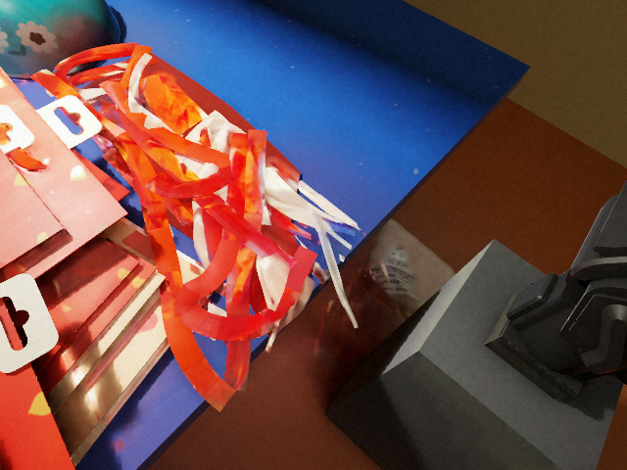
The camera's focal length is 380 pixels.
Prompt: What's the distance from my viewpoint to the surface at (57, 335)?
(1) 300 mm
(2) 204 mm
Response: (2) 204 mm

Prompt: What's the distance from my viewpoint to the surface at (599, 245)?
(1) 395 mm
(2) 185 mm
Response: (2) 185 mm

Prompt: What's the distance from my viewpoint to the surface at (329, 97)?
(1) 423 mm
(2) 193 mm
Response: (1) 423 mm

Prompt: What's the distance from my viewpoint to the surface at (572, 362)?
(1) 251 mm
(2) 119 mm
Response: (1) 251 mm

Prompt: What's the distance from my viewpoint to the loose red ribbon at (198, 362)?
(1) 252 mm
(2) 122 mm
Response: (1) 252 mm

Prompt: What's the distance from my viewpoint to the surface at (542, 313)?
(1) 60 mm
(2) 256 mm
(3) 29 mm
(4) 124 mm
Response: (2) 256 mm

